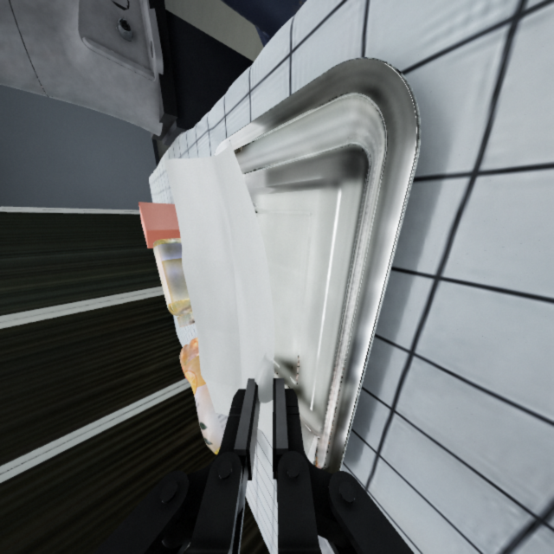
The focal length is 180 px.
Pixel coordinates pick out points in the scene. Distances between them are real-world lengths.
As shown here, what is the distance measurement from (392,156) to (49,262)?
1372 mm

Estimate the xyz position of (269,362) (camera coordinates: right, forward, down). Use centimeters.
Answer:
(-0.4, 10.8, 5.0)

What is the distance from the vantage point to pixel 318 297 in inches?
4.89

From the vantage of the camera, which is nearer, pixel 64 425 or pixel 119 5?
pixel 119 5

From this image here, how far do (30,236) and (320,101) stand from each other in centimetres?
141.5

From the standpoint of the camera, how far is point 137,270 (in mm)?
1034

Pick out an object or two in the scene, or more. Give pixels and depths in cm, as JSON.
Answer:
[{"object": "white sheet", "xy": [236, 291], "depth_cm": 11.8}]

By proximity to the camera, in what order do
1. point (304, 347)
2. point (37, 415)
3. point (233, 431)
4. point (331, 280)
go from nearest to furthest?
point (233, 431)
point (331, 280)
point (304, 347)
point (37, 415)

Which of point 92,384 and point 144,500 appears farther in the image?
point 92,384

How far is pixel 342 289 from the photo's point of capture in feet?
0.36

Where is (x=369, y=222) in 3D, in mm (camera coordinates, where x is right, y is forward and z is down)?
(38, 76, -23)

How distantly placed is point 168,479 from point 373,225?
0.12m

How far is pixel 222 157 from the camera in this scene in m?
0.08

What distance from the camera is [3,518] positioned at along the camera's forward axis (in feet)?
1.81

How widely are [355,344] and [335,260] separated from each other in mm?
48

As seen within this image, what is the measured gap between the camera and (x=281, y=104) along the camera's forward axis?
98 mm

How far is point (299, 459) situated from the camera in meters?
0.07

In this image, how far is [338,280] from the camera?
0.359 feet
